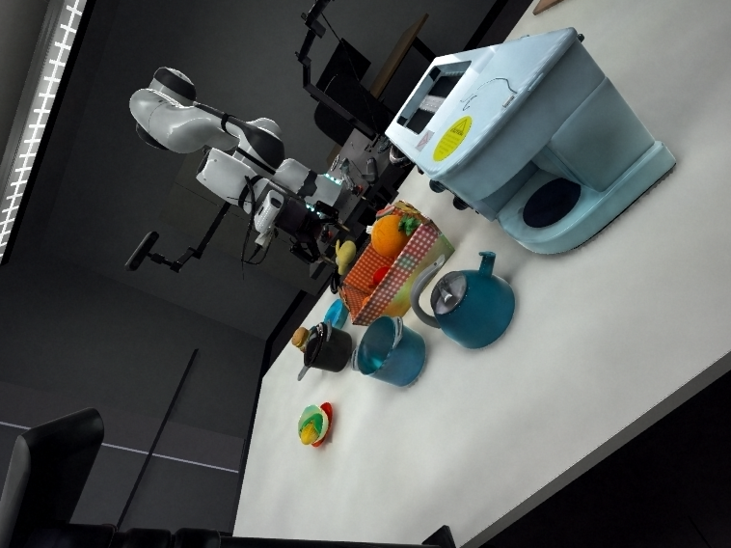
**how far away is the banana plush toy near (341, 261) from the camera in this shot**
~104.1 centimetres

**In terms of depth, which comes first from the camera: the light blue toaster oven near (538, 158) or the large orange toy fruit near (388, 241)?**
the light blue toaster oven

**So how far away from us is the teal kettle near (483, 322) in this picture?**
~43.4 centimetres

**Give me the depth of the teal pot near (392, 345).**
~51.8 centimetres

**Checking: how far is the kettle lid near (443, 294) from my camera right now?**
~45.6 centimetres

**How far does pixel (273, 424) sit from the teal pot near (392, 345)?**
~72.0 centimetres

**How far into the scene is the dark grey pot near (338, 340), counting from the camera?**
~78.1 centimetres

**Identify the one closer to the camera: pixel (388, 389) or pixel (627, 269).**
pixel (627, 269)

